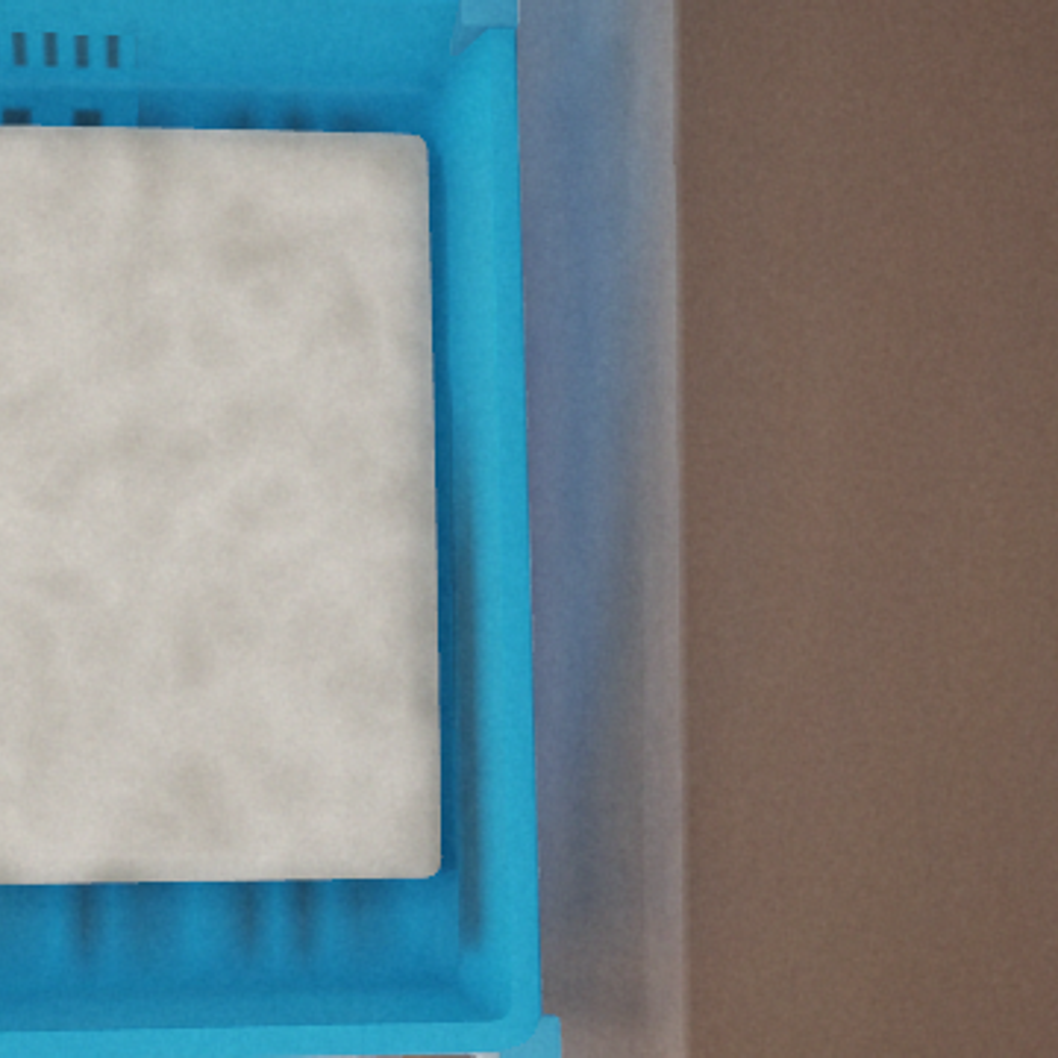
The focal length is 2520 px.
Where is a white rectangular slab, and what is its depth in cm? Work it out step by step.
Pixel: (183, 630)
Opposite edges: (205, 130), (205, 881)
Size in the image = 881 − 130 = 751 px
Real size ≈ 20.7 cm
Depth = focal length × real size ÷ size in the image = 2520 × 20.7 ÷ 751 = 69.5 cm
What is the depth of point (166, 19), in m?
0.695
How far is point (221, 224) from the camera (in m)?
0.696
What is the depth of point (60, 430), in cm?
67.8
